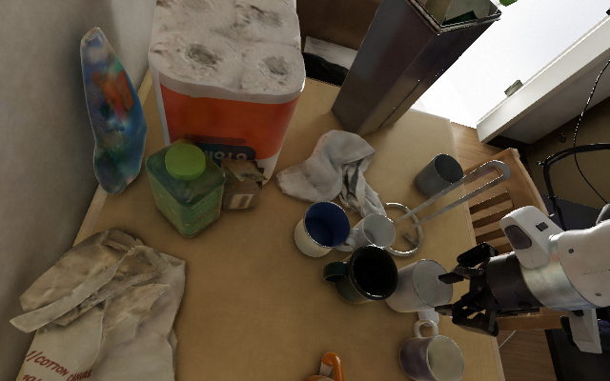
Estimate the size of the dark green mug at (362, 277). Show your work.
Physical size ≈ 12.9 cm
Edge pixels: (337, 291), (394, 262)
Apparent size = sqrt((394 - 337)^2 + (291 - 262)^2) = 64 px
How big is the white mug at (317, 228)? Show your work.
Physical size ≈ 11.5 cm
Edge pixels: (294, 233), (349, 223)
Apparent size = sqrt((349 - 294)^2 + (233 - 223)^2) = 56 px
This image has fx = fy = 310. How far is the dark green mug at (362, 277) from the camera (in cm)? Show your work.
Depth = focal length * physical size / apparent size = 310 * 12.9 / 64 = 62.5 cm
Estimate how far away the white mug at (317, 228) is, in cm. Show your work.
Depth = focal length * physical size / apparent size = 310 * 11.5 / 56 = 63.7 cm
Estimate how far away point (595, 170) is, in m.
1.79
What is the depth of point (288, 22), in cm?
50.4
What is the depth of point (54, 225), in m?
0.50
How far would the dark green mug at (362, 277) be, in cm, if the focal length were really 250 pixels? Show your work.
Depth = focal length * physical size / apparent size = 250 * 12.9 / 64 = 50.4 cm
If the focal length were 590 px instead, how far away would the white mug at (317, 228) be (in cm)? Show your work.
Depth = focal length * physical size / apparent size = 590 * 11.5 / 56 = 121.2 cm
